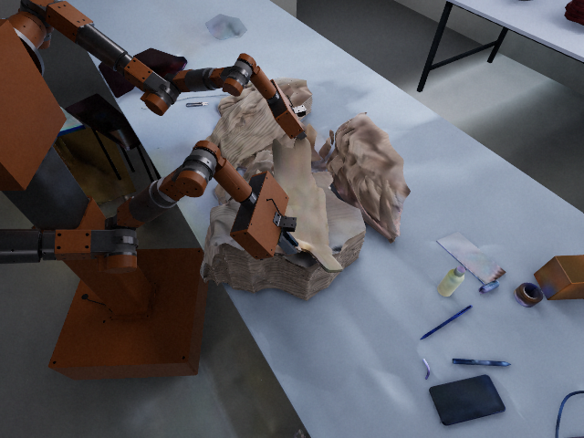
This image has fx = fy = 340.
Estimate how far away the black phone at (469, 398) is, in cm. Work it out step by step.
Actual size: about 16.7 cm
Endpoints: (435, 407), (497, 392)
Size in the image = sqrt((497 - 435)^2 + (407 - 392)^2) = 64 px
Depth = focal length * actual size / size in the image = 340 * 16.7 / 64 = 88.7 cm
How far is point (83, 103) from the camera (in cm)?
193.4
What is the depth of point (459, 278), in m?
0.951
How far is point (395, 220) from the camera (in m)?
1.076
